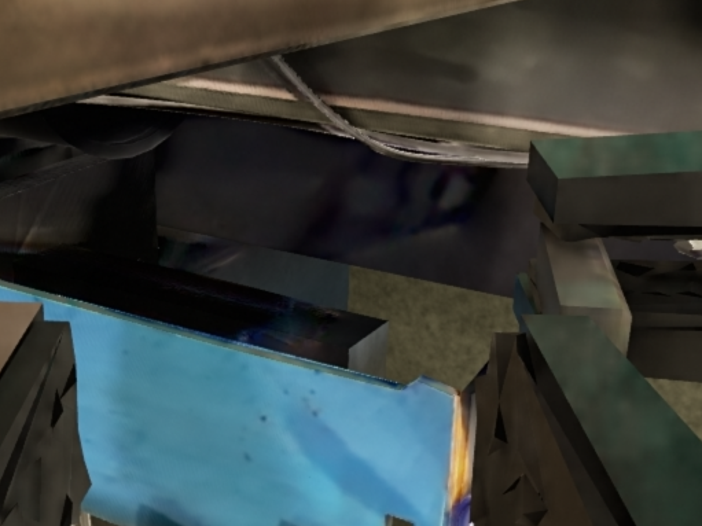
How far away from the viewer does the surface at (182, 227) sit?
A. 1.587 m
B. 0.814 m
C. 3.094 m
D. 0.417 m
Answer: A.
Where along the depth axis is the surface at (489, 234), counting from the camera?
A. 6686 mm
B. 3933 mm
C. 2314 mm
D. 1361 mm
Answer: D.
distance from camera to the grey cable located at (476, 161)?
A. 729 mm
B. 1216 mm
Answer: A.
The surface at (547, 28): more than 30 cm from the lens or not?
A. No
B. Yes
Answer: B.
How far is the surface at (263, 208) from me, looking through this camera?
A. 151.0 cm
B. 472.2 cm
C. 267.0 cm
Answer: A.
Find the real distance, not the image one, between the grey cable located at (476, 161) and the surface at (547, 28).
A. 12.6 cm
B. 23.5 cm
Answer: A.
